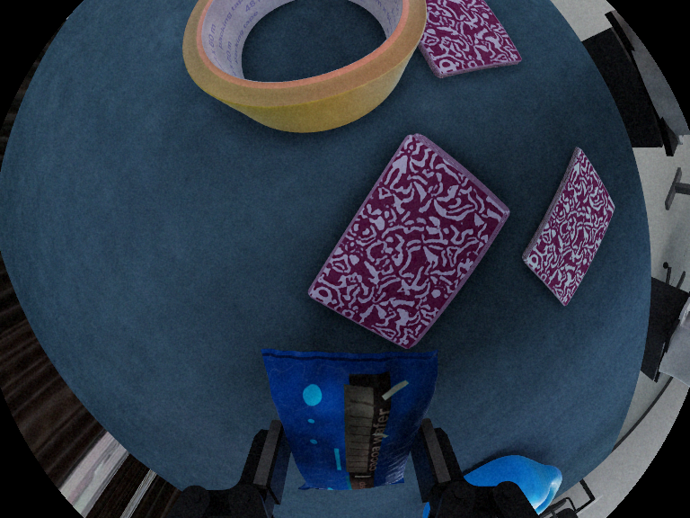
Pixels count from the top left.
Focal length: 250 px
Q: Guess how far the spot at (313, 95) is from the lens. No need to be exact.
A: 0.07 m
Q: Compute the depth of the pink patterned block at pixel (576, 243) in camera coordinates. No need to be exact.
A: 0.12 m
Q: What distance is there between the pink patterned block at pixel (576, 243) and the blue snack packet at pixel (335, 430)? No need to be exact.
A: 0.18 m
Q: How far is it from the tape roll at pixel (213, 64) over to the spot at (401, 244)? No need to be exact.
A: 0.11 m
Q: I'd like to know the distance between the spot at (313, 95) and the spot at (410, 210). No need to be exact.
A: 0.06 m
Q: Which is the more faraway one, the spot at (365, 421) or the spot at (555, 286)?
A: the spot at (555, 286)
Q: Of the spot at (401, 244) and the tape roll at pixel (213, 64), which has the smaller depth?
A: the tape roll at pixel (213, 64)
